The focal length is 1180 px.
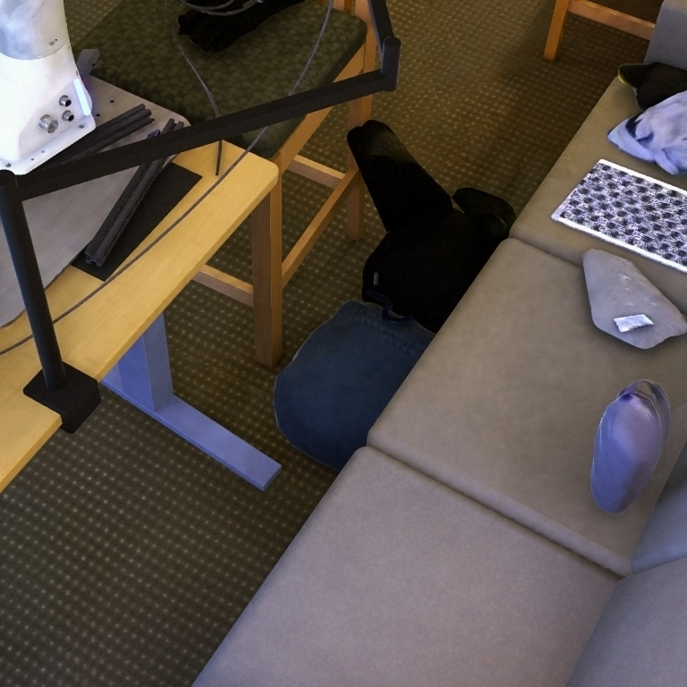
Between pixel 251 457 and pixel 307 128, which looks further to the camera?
pixel 251 457

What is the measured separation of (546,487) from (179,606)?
799 mm

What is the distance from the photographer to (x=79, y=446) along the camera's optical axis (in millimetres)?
2556

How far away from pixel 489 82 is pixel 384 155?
90.9 centimetres

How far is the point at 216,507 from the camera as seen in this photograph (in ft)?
8.146

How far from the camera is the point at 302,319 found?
278.9 centimetres

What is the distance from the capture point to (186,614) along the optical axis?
2.338 meters

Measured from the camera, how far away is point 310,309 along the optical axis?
2808mm

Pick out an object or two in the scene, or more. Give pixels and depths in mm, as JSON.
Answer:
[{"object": "wooden chair", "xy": [627, 25], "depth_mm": 3204}, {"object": "chequered board", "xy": [647, 220], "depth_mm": 2389}]

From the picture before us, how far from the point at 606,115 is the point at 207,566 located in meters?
1.285

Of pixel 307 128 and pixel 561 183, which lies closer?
pixel 307 128

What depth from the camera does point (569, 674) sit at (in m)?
1.819

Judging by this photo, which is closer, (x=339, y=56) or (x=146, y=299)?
(x=146, y=299)

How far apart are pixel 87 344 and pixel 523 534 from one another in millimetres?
787

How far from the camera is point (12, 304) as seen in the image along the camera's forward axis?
1697mm

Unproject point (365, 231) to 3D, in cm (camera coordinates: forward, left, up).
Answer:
(296.5, -5.5, 28.2)

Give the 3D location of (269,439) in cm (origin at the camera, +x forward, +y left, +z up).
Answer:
(258.8, 16.2, -21.1)

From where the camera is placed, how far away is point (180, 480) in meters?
2.517
